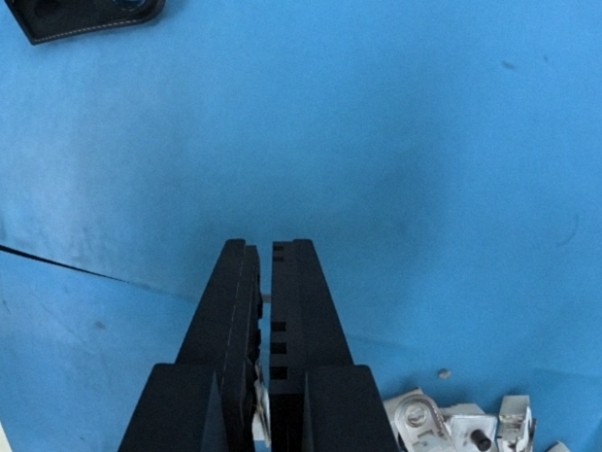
> Compute the x-y correction (end-effector frame, no approach) needed to point the gripper at the black elongated component at column 49, row 1. Answer in centimeters. Tell me briefly.
You'd go 6.4 cm left and 7.0 cm up.
> I want to know the distance between the gripper fingertips and the white component at column 514, row 434. Answer in centimeters. Tell me briefly.
13.4 cm in a straight line.
> In the direction the fingers point, how far is the black elongated component at column 49, row 1 ahead of the jaws in centimeters? Tell me briefly.
About 3.8 cm, forward only.
